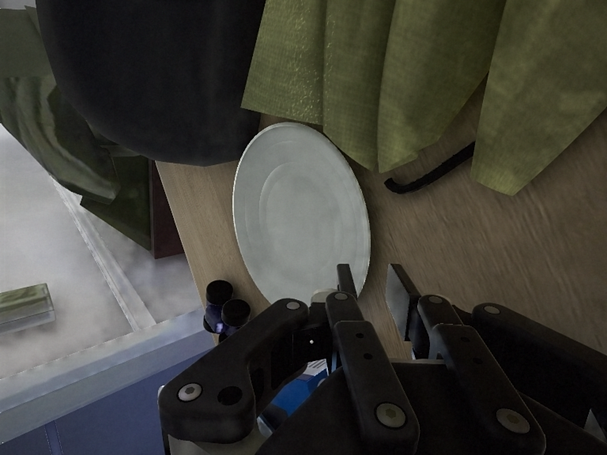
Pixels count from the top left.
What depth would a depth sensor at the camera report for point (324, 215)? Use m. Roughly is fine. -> That's 0.25 m.
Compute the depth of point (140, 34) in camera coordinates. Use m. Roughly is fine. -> Around 0.21 m.
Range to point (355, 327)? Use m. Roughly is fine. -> About 0.10 m.
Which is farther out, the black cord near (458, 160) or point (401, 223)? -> That would be point (401, 223).
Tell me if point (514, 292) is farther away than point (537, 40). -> Yes.
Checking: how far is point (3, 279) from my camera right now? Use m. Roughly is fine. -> About 0.90 m from the camera.
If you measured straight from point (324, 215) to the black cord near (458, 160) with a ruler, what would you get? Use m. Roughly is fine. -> I'd say 0.11 m.
